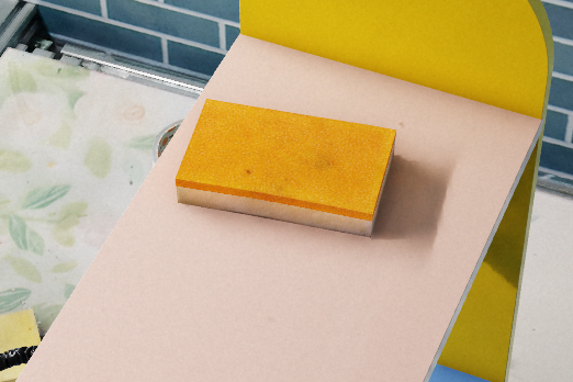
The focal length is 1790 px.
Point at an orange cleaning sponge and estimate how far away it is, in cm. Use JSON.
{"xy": [309, 178], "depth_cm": 102.1}
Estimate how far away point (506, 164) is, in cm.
105.7
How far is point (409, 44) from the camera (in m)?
1.082
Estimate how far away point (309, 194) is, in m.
1.012
